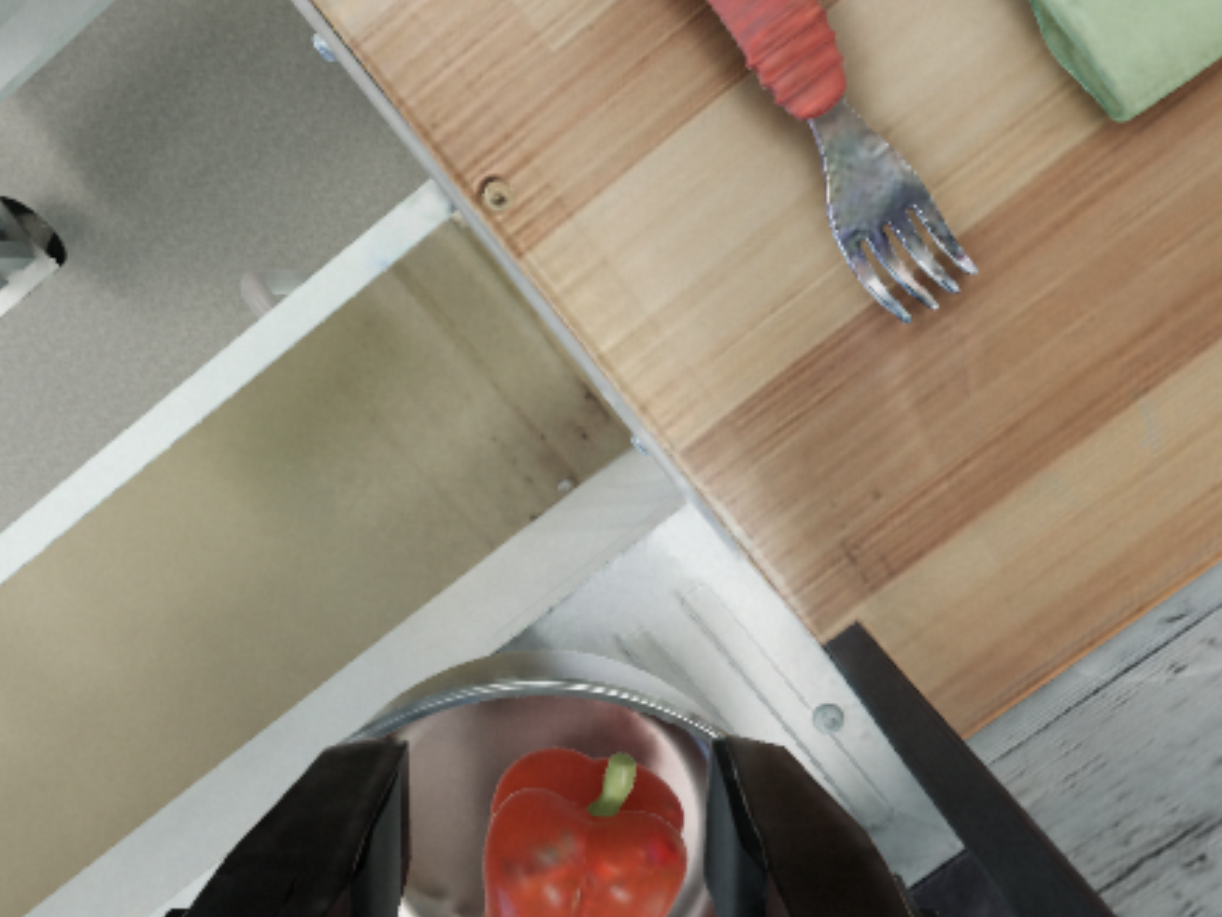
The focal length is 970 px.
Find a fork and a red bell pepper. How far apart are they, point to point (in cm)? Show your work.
Fork: pixel (772, 9), depth ~ 20.2 cm
Red bell pepper: pixel (618, 870), depth ~ 18.5 cm
Offset across the image ~ 17.6 cm
Depth offset = 20.2 - 18.5 = 1.7 cm
Total distance = sqrt(offset across the image**2 + depth offset**2) = sqrt(17.6**2 + 1.7**2) = 17.7 cm
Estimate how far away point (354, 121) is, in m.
0.706
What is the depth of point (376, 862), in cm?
12.3
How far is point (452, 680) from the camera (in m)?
0.188
